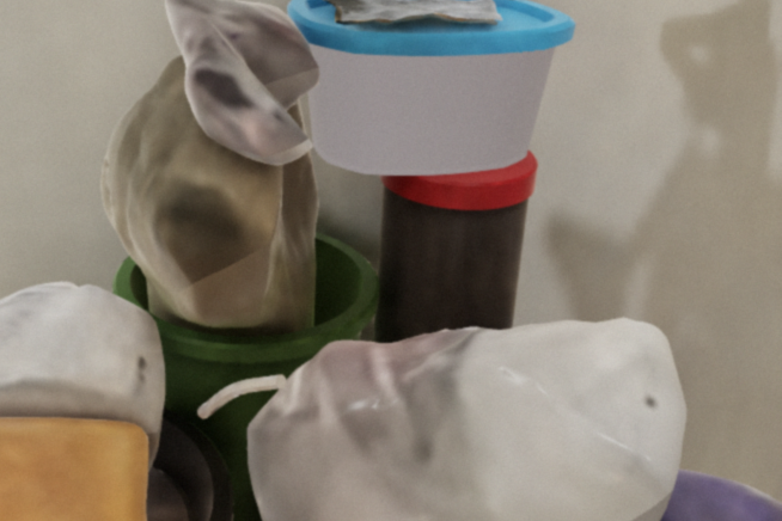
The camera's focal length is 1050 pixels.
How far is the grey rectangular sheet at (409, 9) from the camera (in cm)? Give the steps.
Actual span ≈ 9.4 cm
Opposite edges: (336, 9), (496, 9)
Span in pixels = 496 - 336 = 160 px
Distance from the camera = focal length * actual span / span in pixels = 1050 * 9.4 / 160 = 61.7 cm
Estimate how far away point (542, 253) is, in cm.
74.5
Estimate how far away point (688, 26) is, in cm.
69.0
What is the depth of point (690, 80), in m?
0.705
